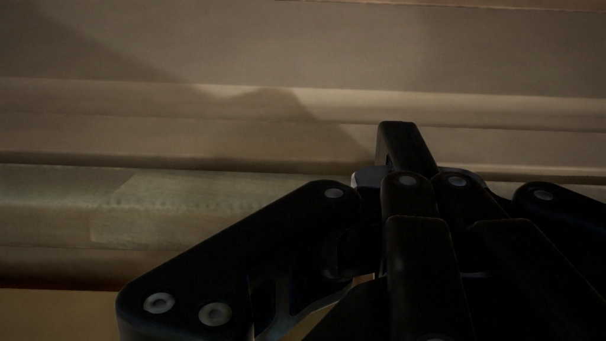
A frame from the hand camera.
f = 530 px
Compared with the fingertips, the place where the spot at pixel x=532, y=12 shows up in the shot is higher.
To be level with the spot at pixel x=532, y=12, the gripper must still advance 13.5 cm.
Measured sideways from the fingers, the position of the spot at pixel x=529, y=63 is 7.4 cm right.
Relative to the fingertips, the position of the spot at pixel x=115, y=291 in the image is lower.
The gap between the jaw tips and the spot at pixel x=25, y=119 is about 13.4 cm.
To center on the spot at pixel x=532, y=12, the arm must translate right.
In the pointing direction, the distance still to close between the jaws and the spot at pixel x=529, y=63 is 8.1 cm.
